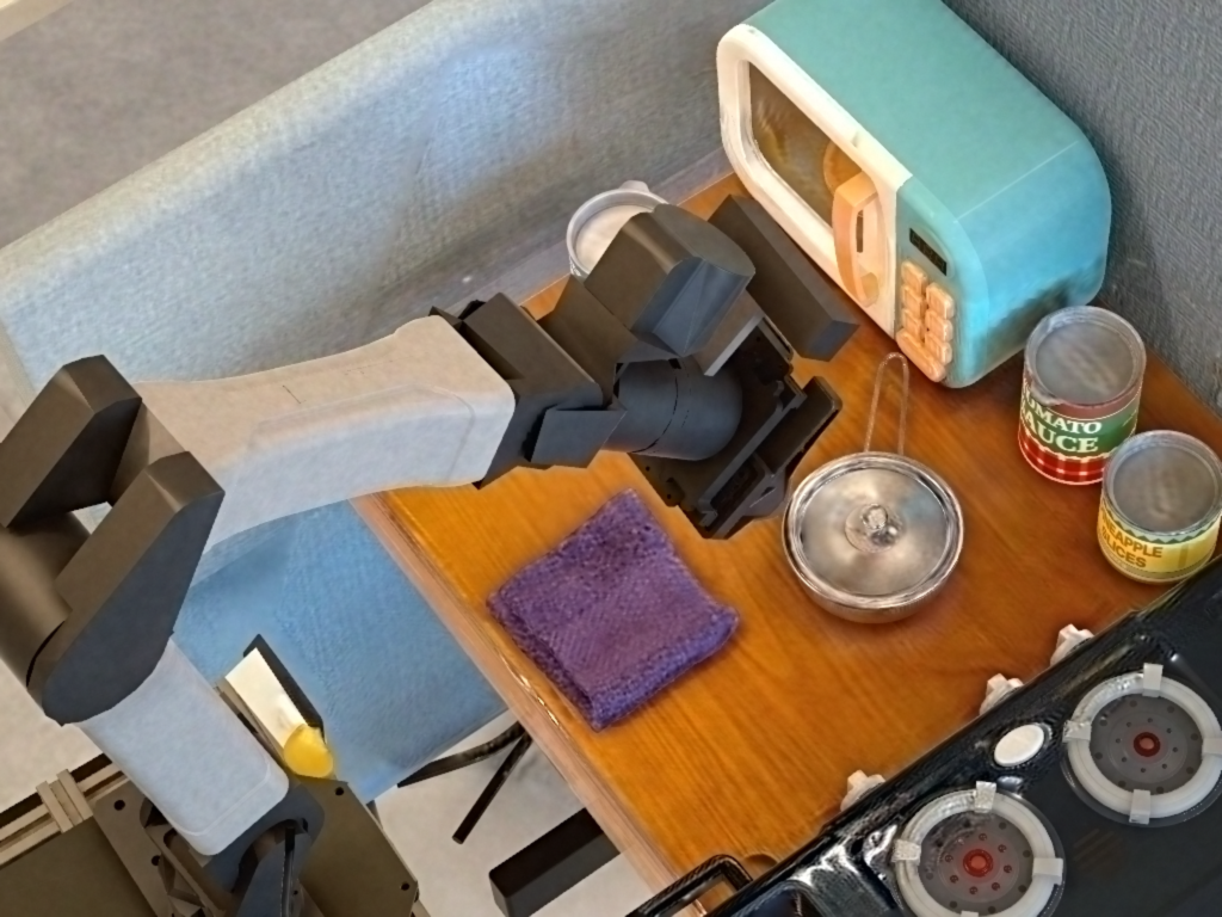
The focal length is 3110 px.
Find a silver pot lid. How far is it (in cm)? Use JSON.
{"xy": [866, 545], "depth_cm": 169.8}
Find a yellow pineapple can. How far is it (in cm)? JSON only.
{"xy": [1178, 475], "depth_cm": 168.7}
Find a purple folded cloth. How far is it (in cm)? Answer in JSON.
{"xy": [623, 567], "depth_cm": 172.5}
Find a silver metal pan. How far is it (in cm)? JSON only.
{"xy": [838, 608], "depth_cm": 169.6}
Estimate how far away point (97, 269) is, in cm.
175.1
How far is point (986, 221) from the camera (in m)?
1.67
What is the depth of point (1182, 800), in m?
1.59
